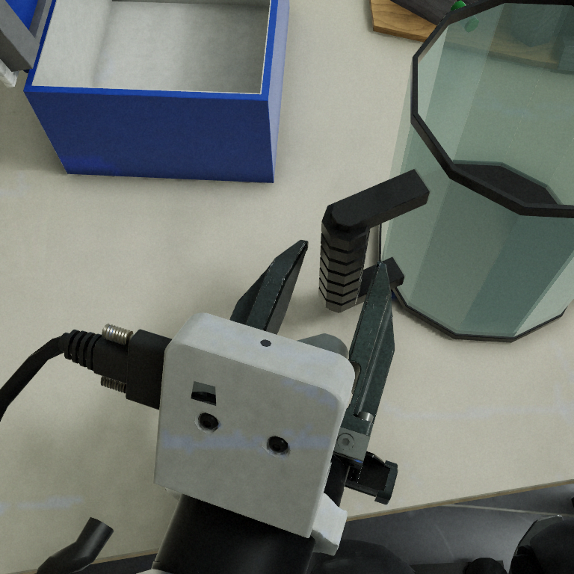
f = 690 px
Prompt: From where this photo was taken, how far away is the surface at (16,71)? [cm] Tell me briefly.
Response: From the viewpoint of this photo, the surface at (16,71) is 32.5 cm away.

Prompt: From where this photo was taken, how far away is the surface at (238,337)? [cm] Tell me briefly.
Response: From the viewpoint of this photo, the surface at (238,337) is 18.2 cm away.

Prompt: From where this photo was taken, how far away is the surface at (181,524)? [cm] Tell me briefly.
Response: From the viewpoint of this photo, the surface at (181,524) is 22.3 cm away.

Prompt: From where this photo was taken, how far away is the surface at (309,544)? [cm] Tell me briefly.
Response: From the viewpoint of this photo, the surface at (309,544) is 22.8 cm away.

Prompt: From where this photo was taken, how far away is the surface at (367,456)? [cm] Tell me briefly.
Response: From the viewpoint of this photo, the surface at (367,456) is 25.4 cm away.

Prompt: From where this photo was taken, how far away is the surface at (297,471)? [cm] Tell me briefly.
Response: From the viewpoint of this photo, the surface at (297,471) is 18.7 cm away.

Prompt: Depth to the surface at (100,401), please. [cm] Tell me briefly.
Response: The surface at (100,401) is at a depth of 33.1 cm.

